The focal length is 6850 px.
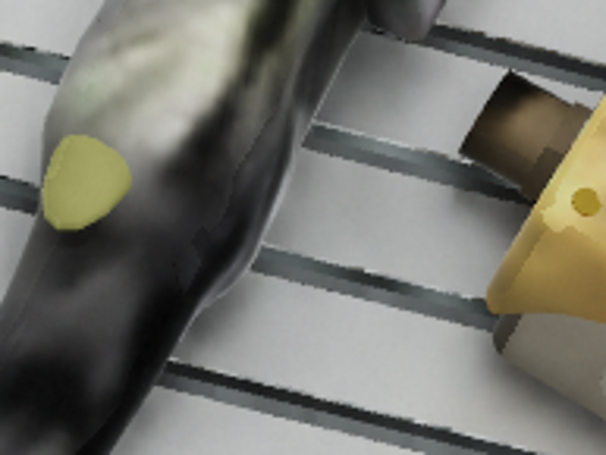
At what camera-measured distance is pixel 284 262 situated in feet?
4.50

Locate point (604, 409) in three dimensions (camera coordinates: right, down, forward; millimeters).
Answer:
(60, 36, 1358)

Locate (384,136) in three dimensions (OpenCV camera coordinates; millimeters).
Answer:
(16, -18, 1384)

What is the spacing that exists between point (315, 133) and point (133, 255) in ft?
0.27

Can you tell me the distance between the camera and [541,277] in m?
1.33

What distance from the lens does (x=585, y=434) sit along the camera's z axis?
136.4 cm

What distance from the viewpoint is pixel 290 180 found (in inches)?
53.03

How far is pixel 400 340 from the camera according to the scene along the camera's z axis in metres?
1.36

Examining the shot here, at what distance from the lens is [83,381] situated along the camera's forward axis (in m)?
1.31

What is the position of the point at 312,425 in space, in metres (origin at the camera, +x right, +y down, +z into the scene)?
(0.002, 0.039, 1.350)

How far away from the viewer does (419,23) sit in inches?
53.37

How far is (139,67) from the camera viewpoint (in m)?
1.32

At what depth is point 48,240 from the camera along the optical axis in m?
1.32
